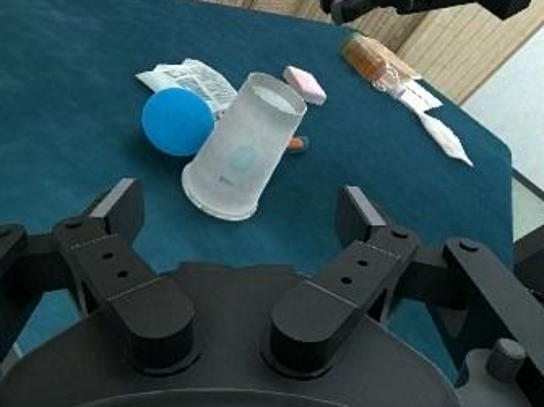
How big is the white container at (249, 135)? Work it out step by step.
Actual size: about 12.4 cm
Opposite edges: (208, 213), (275, 78)
Apparent size = sqrt((275 - 208)^2 + (213 - 78)^2) = 151 px
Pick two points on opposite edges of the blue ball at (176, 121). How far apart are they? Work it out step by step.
Actual size: about 5.7 cm
Opposite edges: (159, 149), (195, 92)
Apparent size = sqrt((195 - 159)^2 + (149 - 92)^2) = 67 px
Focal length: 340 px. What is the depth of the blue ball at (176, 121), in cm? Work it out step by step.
Distance from the camera = focal length * actual size / apparent size = 340 * 5.7 / 67 = 28.9 cm
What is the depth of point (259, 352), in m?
0.065
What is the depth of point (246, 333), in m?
0.069
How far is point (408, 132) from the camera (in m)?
0.723
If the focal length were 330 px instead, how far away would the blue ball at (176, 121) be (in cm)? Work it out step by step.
Distance from the camera = focal length * actual size / apparent size = 330 * 5.7 / 67 = 28.1 cm
